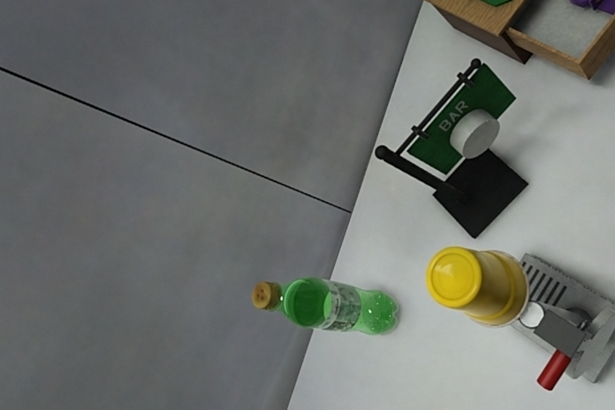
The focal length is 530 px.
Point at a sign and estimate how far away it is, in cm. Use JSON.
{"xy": [479, 182], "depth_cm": 70.8}
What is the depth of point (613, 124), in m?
0.63
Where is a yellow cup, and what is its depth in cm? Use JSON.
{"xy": [459, 277], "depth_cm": 43.6}
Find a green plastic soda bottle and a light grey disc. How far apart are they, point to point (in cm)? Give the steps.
Green plastic soda bottle: at (341, 309), depth ≈ 63.8 cm
Light grey disc: at (463, 137), depth ≈ 58.7 cm
Offset across the image ≈ 24.5 cm
Depth offset = 63.8 - 58.7 = 5.1 cm
Straight-line distance = √(offset across the image² + depth offset²) = √(24.5² + 5.1²) = 25.0 cm
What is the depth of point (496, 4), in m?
0.66
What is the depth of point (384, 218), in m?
0.81
